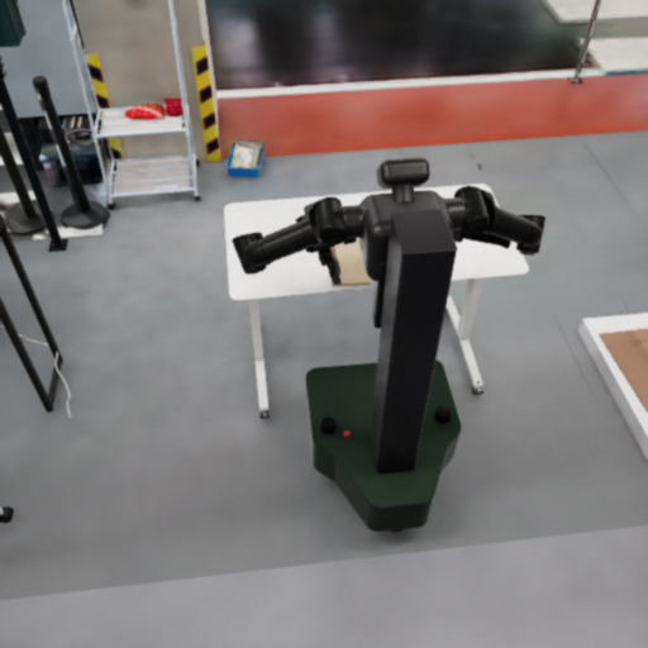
How far is the spot at pixel (x=186, y=482) from me, looking through this camera? Answer in m.

3.01 m

Determine whether the spot at pixel (x=537, y=622) or the rack seen at (x=176, y=127) is closer to the camera.

the spot at pixel (x=537, y=622)

Please tell me the depth of the spot at pixel (x=196, y=233) as seen from the camera. Answer in m.

4.16 m

Along the viewing direction, how far away is the spot at pixel (x=133, y=552)? Answer in m.

2.80 m

Could you estimate how far the spot at pixel (x=372, y=596) is from the camera? Answer in m.

2.67 m

What is the direct line distance between the spot at pixel (x=196, y=233) and the rack seen at (x=176, y=127)? Answer in m.

0.63 m

